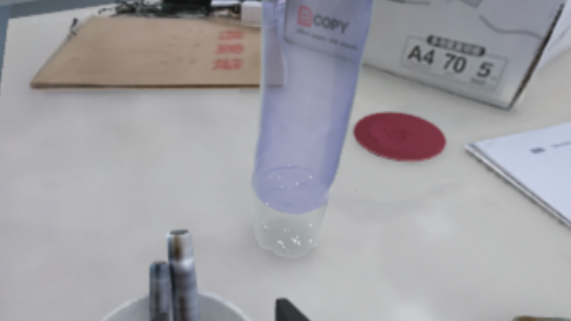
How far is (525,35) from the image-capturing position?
48.4 centimetres

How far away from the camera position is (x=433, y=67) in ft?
1.794

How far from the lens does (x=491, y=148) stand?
1.489ft

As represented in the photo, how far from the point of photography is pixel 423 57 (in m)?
0.548

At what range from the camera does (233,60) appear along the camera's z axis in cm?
59.2

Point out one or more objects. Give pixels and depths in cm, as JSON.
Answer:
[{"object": "brown paper envelope", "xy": [117, 47], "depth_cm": 61.8}, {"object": "red round coaster", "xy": [397, 143], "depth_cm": 45.4}]

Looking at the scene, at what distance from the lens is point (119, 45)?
624 mm

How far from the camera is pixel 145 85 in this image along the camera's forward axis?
1.705 ft
